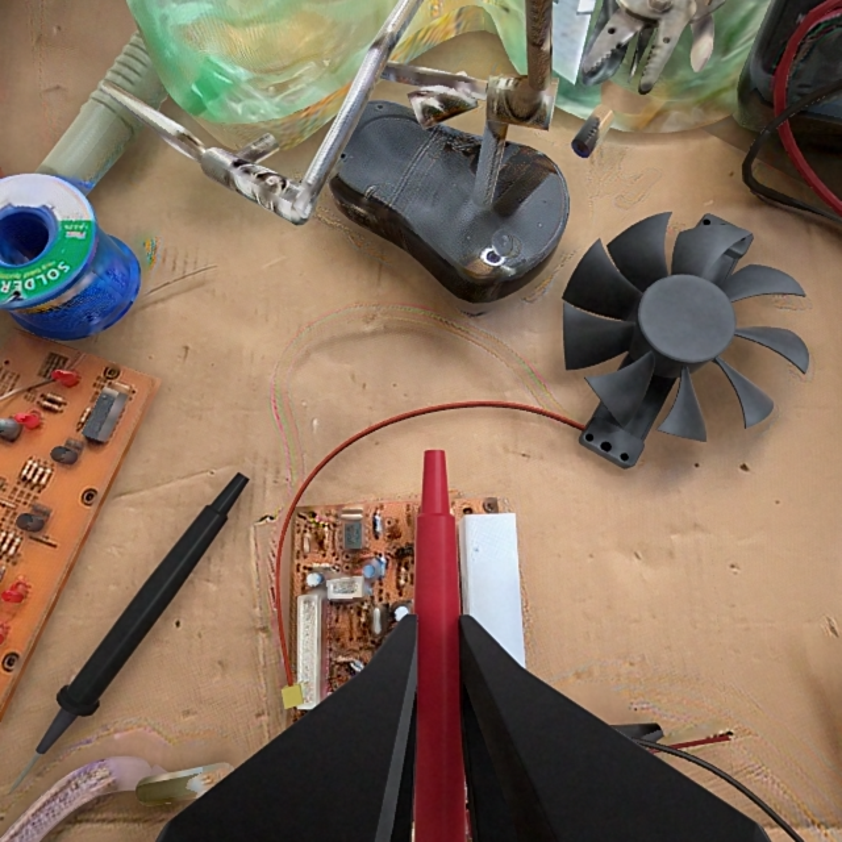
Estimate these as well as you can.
Operator: in my own camera frame should I move up or down so I'm pointing straight at the blue solder wire spool located at (69, 249)
[A] down
[B] up
Robot: B
Operator: Are the gripper and the black multimeter probe located at (96, 672) aligned to within 0.05 m?
[A] No
[B] Yes
Robot: A
Operator: Which one, up or down in the camera frame, makes the tool point straight at the dark grey fan located at (695, 304)?
[A] up
[B] down
Robot: A
Operator: Ignoring left-right and up-down, how far ahead of the fingers along the tool axis is the dark grey fan located at (695, 304)?
[A] 0.047 m
[B] 0.093 m
[C] 0.024 m
Robot: B
Operator: The blue solder wire spool located at (69, 249), left of the hand or right of it?
[A] left
[B] right
Robot: A
